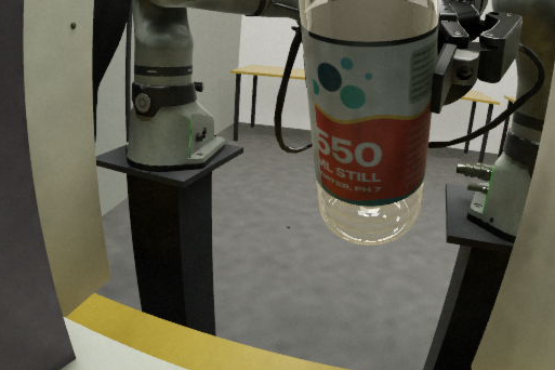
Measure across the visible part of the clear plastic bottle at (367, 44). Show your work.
Physical span: about 5.8 cm
Edges: (303, 44), (437, 44)
Span in pixels = 437 - 303 = 134 px
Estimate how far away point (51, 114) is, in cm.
37.2
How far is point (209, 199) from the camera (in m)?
0.88
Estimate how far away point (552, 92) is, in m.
0.32
